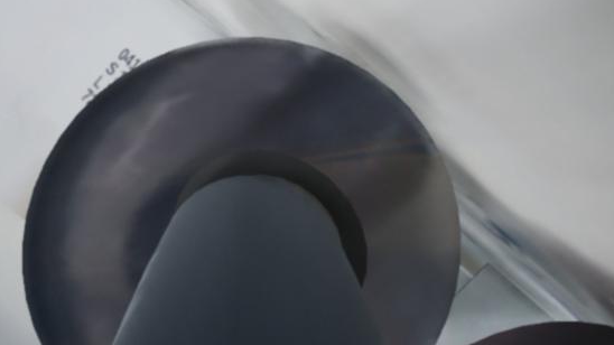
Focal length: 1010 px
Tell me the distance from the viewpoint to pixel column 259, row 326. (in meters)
0.105 meters
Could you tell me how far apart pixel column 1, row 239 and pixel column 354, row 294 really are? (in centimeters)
38.3 centimeters
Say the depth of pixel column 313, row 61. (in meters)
0.307 meters
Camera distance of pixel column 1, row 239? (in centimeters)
50.1 centimeters
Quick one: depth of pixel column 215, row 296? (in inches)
4.7 inches
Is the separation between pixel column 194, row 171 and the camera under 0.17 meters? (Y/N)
N
